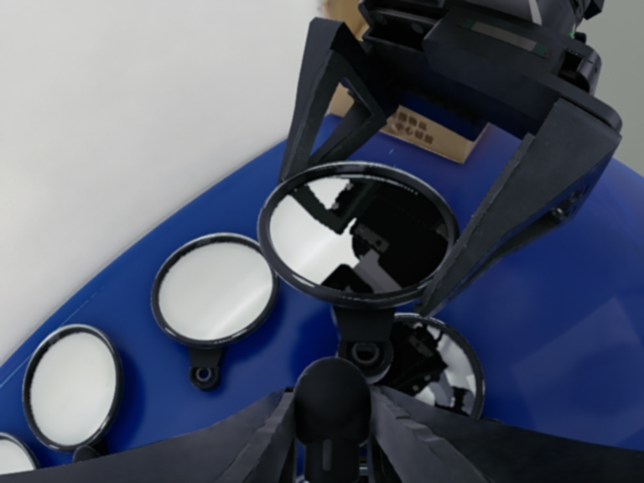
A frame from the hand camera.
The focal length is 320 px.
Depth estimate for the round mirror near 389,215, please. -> It's 0.125 meters away.
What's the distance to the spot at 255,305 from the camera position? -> 0.172 meters, roughly.
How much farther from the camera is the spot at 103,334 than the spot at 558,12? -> Approximately 0.071 meters.
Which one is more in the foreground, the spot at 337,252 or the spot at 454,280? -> The spot at 454,280, it seems.
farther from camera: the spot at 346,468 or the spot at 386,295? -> My answer is the spot at 386,295.
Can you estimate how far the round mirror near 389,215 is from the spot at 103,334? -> They're about 0.169 meters apart.
